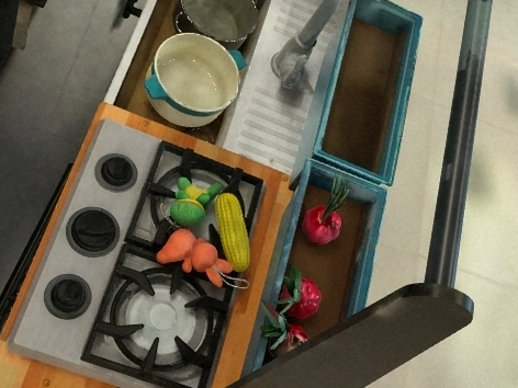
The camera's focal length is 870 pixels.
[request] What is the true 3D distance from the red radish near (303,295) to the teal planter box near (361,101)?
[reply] About 293 millimeters, straight-line.
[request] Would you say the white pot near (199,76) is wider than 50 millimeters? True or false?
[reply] true
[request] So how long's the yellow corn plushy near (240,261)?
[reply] 93 millimeters end to end.
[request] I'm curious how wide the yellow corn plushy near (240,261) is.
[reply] About 31 millimeters, judging by the image.
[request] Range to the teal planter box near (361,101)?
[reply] I'd estimate 1084 millimeters.
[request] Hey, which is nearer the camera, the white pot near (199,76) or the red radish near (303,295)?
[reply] The red radish, I think.
